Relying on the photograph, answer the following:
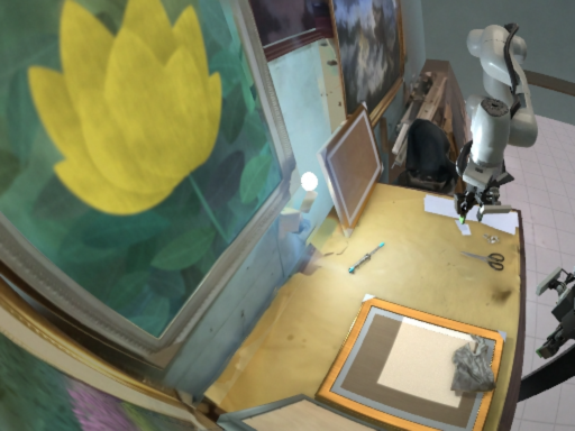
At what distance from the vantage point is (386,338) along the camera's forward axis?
0.696 metres

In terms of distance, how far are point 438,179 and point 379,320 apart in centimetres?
95.3

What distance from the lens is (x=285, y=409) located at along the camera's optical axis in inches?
19.32

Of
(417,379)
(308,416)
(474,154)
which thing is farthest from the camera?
(417,379)

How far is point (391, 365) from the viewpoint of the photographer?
0.634 m

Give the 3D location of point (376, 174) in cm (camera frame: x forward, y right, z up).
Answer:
(119.9, 40.8, 18.7)

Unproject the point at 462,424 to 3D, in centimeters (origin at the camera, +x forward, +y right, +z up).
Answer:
(44.8, 44.1, -52.9)

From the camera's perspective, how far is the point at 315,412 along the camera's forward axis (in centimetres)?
52.7

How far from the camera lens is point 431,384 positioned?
0.559m

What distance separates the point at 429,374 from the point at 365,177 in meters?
0.787

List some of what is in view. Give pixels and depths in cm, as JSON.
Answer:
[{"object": "white paper", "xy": [447, 210], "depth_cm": 98.0}, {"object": "grey cloth rag", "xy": [467, 372], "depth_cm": 53.2}]

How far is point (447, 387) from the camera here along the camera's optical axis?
0.537 m

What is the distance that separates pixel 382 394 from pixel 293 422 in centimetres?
28.8

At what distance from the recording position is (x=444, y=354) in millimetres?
608

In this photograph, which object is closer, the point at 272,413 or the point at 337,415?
the point at 272,413

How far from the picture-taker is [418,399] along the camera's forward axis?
0.542 m

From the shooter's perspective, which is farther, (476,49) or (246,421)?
(476,49)

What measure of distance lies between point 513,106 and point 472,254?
543 millimetres
